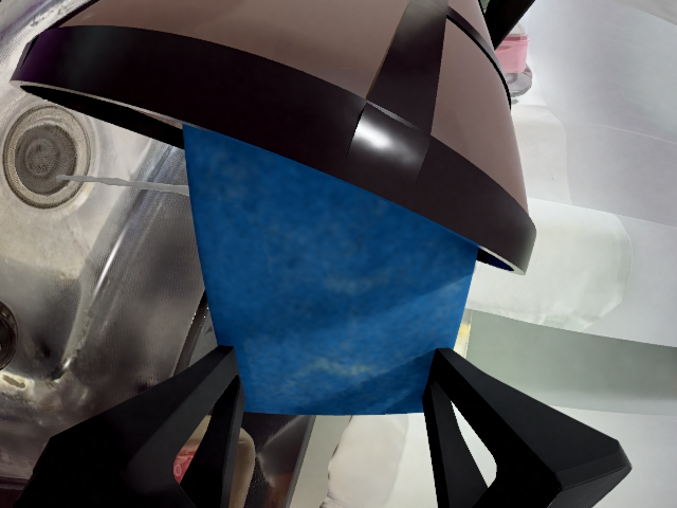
- What's the depth of pixel column 435, row 389 in this frame, in centimetres?
- 10.4 cm
- What's the depth of pixel column 663, row 58 in this frame, in centimetres?
- 50.0 cm
- What's the depth of pixel column 171, row 62 in this frame, in centimetres?
- 2.2 cm
- What's the depth of pixel column 221, row 192 in this frame, in centimetres?
- 7.7 cm
- What's the depth of pixel column 31, row 363 in this frame, in centimetres?
- 28.6 cm
- What's the depth of pixel column 551, row 199 in this frame, in centimetres?
- 47.4 cm
- What's the depth of pixel column 22, row 111 in this frame, in centimetres?
- 24.9 cm
